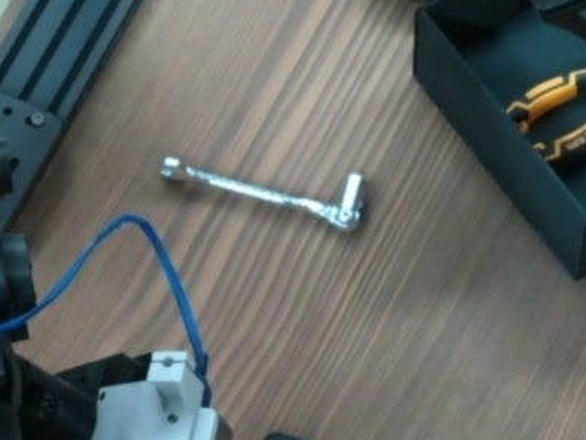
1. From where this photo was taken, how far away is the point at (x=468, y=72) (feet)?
Around 7.0 feet
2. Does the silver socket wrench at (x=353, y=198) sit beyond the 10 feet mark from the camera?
No
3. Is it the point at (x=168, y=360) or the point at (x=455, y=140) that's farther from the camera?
The point at (x=455, y=140)
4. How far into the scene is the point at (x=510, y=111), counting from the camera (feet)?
Around 7.2 feet
